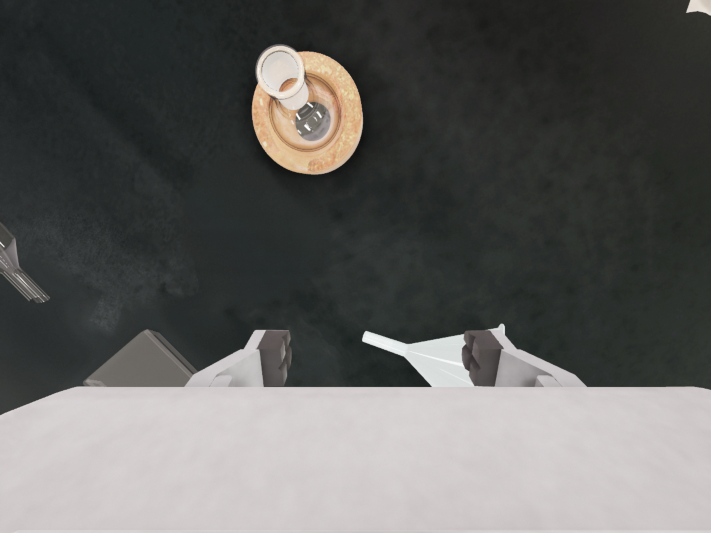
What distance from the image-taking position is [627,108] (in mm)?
235

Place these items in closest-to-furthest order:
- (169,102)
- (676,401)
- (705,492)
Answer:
(705,492) → (676,401) → (169,102)

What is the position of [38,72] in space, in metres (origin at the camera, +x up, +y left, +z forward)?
(0.156, 0.255, 0.252)

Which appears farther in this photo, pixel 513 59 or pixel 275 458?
pixel 513 59

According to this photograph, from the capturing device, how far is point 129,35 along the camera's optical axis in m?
0.241

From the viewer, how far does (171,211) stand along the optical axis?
10.81 inches

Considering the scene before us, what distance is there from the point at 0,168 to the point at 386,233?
34.1 cm

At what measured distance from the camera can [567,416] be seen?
0.078 metres

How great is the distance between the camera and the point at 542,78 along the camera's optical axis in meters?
0.233

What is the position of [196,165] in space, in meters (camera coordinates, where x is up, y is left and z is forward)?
(0.085, 0.134, 0.264)

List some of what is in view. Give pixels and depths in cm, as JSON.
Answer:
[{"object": "round bottom flask", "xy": [305, 94], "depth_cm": 17.5}]

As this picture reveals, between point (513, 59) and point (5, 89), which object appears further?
point (5, 89)

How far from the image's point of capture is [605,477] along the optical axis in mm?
64

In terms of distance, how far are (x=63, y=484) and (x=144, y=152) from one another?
272mm

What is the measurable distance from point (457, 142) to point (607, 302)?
0.192 meters

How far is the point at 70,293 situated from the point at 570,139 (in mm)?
461

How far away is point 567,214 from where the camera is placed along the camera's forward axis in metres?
0.257

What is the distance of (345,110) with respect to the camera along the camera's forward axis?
0.219 m
